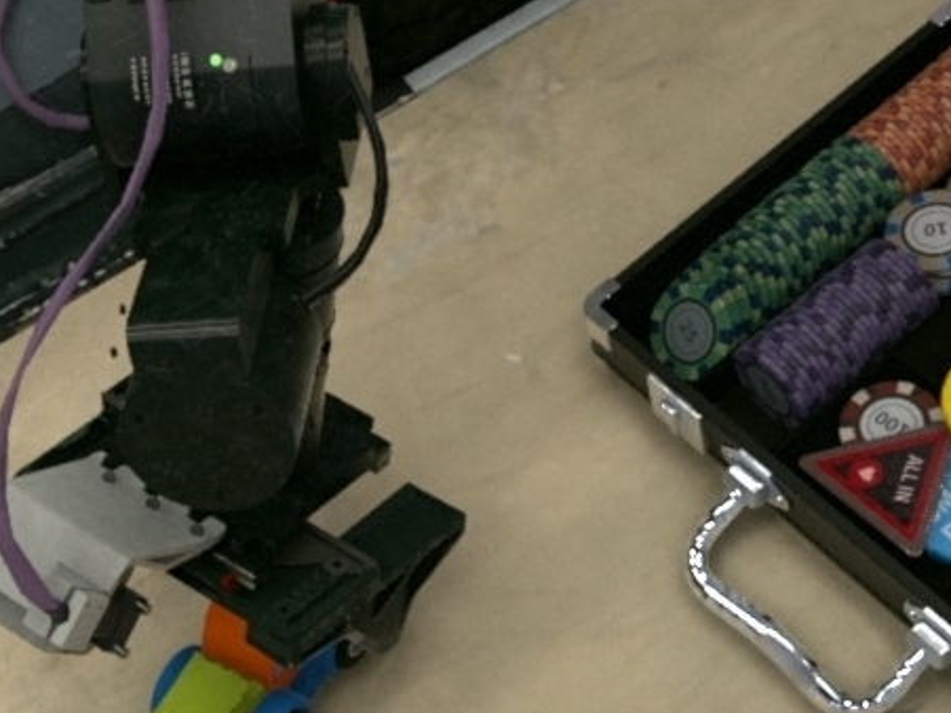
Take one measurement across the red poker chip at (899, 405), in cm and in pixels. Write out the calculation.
Real size: about 3.6 cm
Endpoints: (839, 420), (934, 397)
Apparent size = sqrt((934 - 839)^2 + (420 - 397)^2) = 98 px
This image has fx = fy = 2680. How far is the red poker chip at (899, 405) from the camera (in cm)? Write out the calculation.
Distance from the camera = focal length * real size / apparent size = 2680 * 3.6 / 98 = 98.4 cm
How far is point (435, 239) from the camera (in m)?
1.134
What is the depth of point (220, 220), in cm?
84.4
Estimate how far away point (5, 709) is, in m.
1.074
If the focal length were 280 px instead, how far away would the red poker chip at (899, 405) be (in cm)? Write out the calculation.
Distance from the camera = focal length * real size / apparent size = 280 * 3.6 / 98 = 10.3 cm
